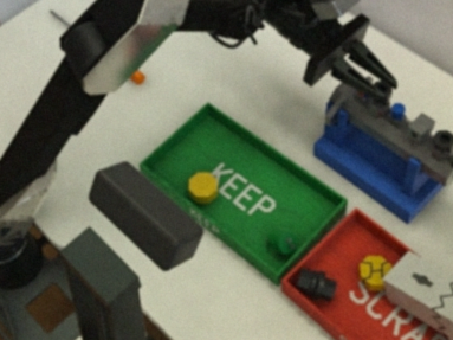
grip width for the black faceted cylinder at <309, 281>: 49 mm
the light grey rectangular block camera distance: 946 mm
